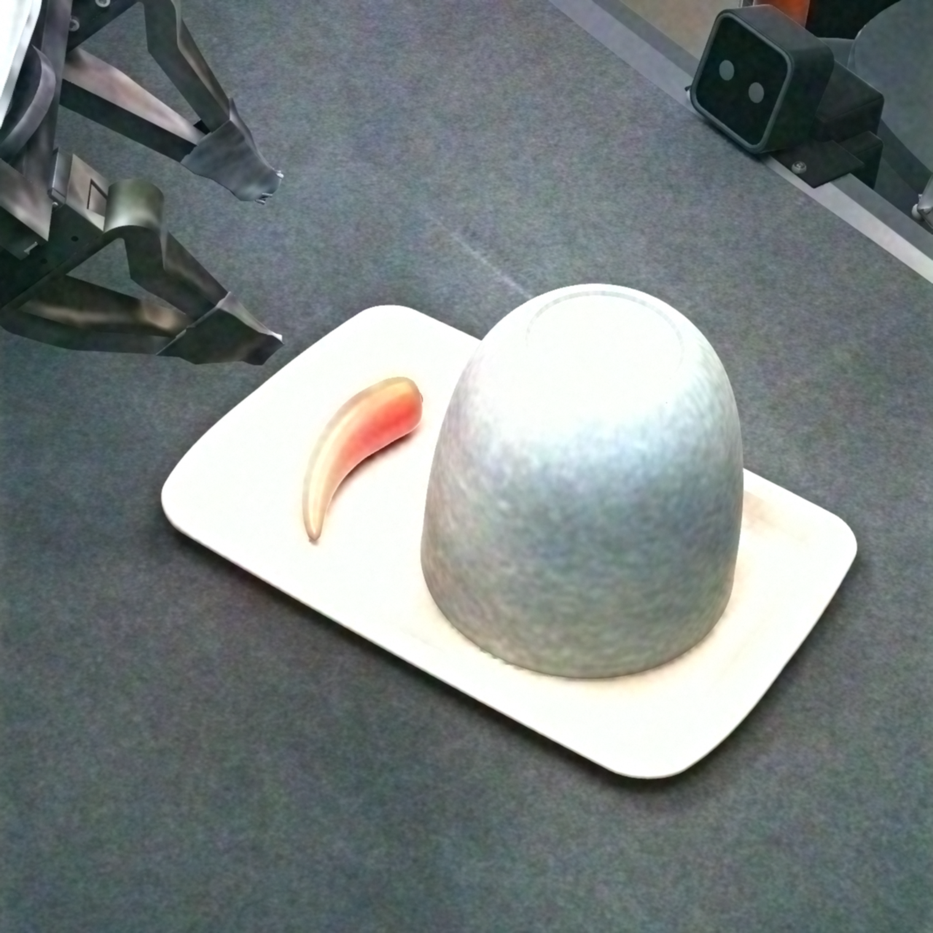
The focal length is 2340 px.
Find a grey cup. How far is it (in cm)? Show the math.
Position in the image: (611, 456)
Edges: (562, 677), (611, 285)
Apparent size = √((611 - 562)² + (677 - 285)²) = 395 px
True size ≈ 12.5 cm
Distance = focal length · true size / apparent size = 2340 · 12.5 / 395 = 74.1 cm
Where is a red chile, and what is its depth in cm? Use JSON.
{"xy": [377, 418], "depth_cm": 80.6}
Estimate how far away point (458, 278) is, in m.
0.89
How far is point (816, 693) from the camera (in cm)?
75.3
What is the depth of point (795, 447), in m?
0.84
